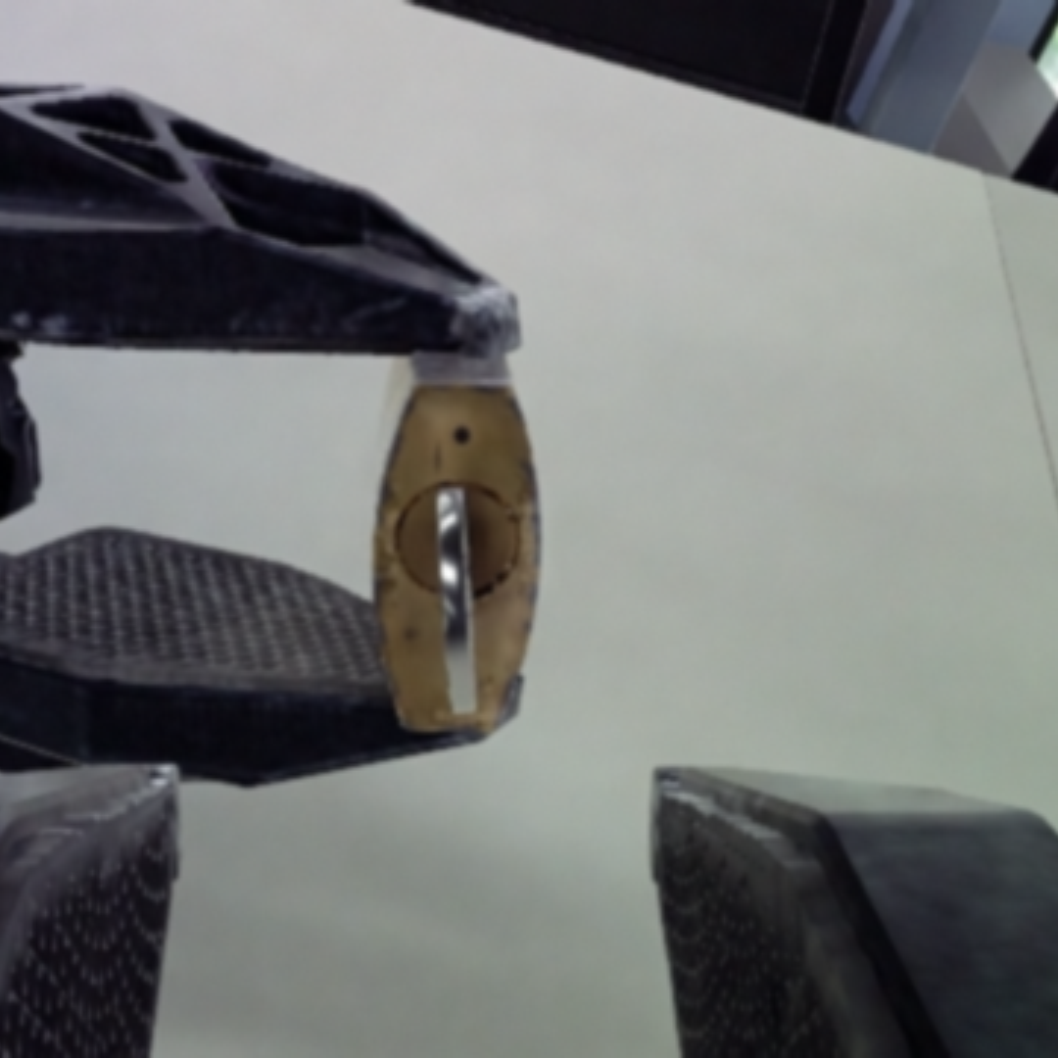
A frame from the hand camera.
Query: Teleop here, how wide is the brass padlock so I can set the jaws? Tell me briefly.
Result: The real width of the brass padlock is roughly 1.1cm.
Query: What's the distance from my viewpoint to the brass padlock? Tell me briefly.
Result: The camera sees the brass padlock at a depth of 11.1cm.
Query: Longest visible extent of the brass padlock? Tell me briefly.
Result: The longest side of the brass padlock is approximately 2.6cm.
